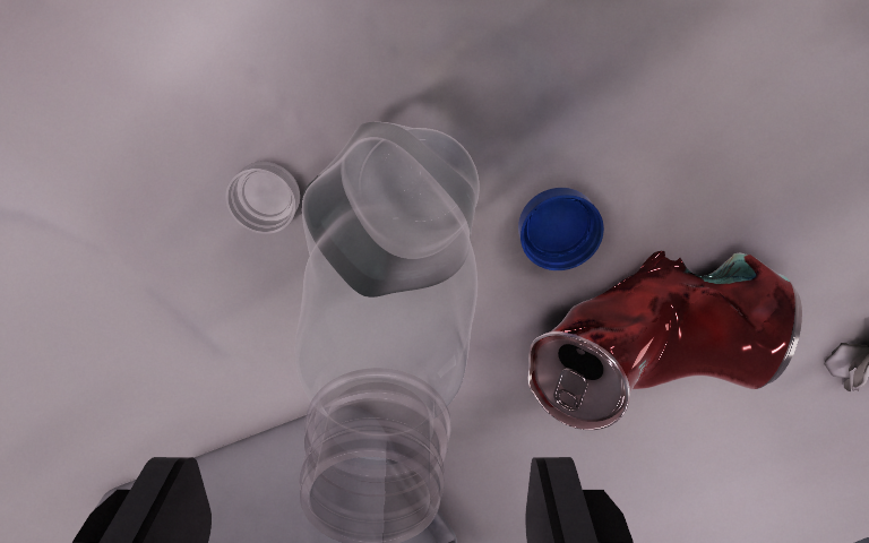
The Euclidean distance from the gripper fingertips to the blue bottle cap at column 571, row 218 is 20.2 centimeters.
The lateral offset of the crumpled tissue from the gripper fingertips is 24.4 centimeters right.
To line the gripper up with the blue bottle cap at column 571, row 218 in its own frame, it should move 8.1 centimeters right and 2.2 centimeters down.
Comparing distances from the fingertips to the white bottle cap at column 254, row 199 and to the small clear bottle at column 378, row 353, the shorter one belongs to the small clear bottle.
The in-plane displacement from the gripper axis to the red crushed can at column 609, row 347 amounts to 9.3 centimeters right and 6.6 centimeters down.
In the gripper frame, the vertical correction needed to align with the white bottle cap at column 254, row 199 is 1.2 centimeters down.
